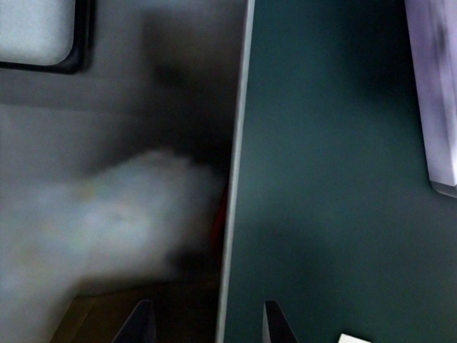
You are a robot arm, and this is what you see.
Relative to the TCP, is pixel (431, 301) off to the right? Yes or no? Answer: yes
Does pixel (442, 176) lie closer than 5.2 cm to the tips of the claw? Yes or no? Answer: no
how far left-right is pixel (372, 165) relative to the hand
Report lengths in centimetres. Positive means left. Answer: -6.3
How far ahead, along the approach direction, is pixel (372, 165) from the gripper fingers (centimetres)? Answer: 7.4
